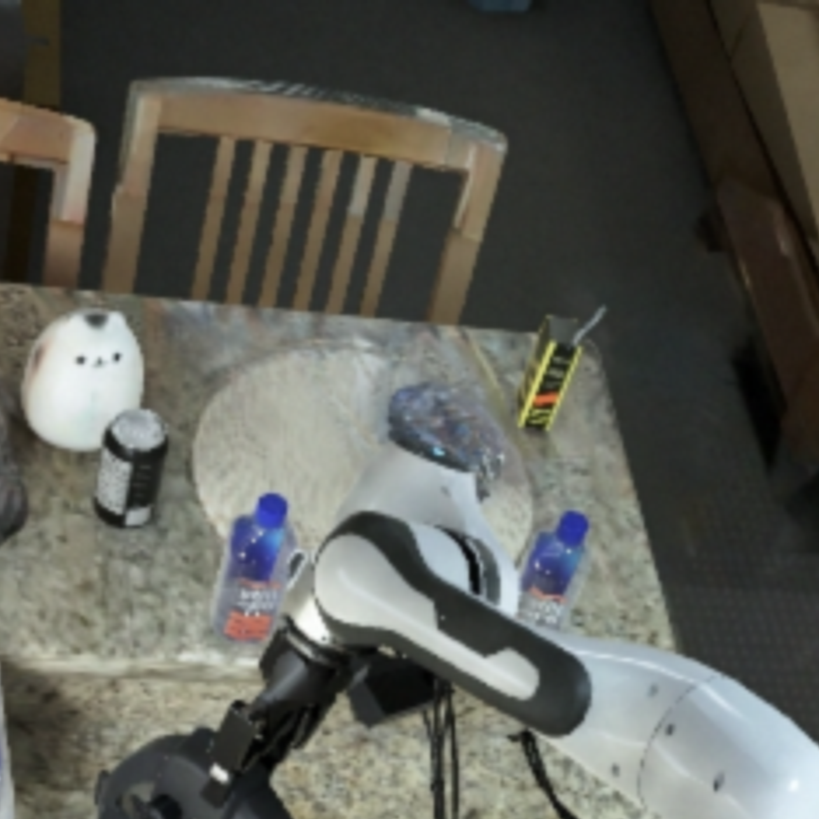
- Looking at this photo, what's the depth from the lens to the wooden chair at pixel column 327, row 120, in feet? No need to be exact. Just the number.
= 8
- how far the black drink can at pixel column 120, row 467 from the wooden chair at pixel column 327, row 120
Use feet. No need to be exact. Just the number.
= 2
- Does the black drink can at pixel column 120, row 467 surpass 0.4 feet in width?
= nope
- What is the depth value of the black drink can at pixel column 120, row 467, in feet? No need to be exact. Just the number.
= 6
